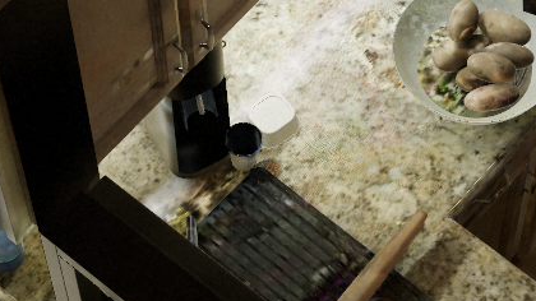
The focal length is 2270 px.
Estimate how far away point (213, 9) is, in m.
3.418
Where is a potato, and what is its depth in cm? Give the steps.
Pixel: (472, 100)
Opposite edges: (466, 97), (519, 97)
Size in pixels = 519 - 466 = 53 px
Actual size ≈ 9.2 cm
Distance = focal length · actual size / size in pixels = 2270 · 9.2 / 53 = 394.0 cm
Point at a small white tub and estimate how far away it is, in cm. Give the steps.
Pixel: (285, 114)
Opposite edges: (258, 100), (286, 140)
Size in pixels = √((286 - 258)² + (140 - 100)²) = 49 px
Actual size ≈ 8.5 cm
Distance = focal length · actual size / size in pixels = 2270 · 8.5 / 49 = 393.8 cm
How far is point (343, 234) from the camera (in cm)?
388.9
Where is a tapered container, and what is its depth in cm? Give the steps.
Pixel: (244, 156)
Opposite edges: (226, 146), (261, 146)
Size in pixels = 261 - 226 = 35 px
Actual size ≈ 6.1 cm
Distance = focal length · actual size / size in pixels = 2270 · 6.1 / 35 = 395.6 cm
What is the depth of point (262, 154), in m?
3.976
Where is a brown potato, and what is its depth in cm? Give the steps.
Pixel: (484, 66)
Opposite edges: (467, 60), (515, 75)
Size in pixels = √((515 - 467)² + (75 - 60)²) = 50 px
Actual size ≈ 8.7 cm
Distance = focal length · actual size / size in pixels = 2270 · 8.7 / 50 = 395.0 cm
